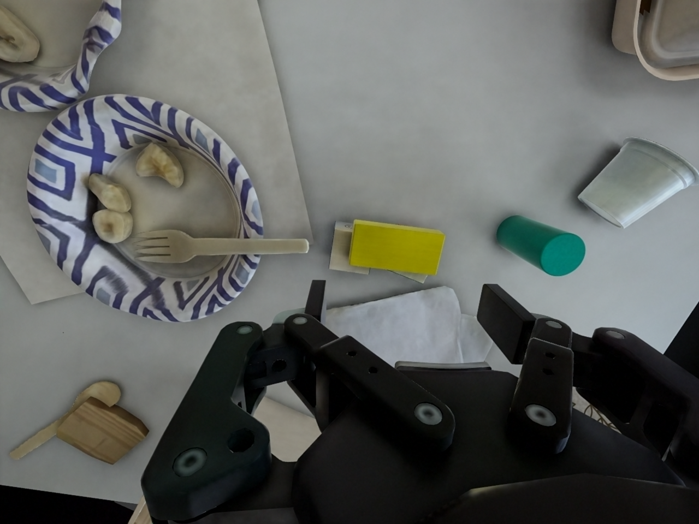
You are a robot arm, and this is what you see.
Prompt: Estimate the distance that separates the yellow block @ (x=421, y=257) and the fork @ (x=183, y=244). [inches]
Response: 6.7

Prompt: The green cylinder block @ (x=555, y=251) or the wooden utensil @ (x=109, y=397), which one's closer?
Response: green cylinder block

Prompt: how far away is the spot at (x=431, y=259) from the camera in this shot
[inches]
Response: 8.2

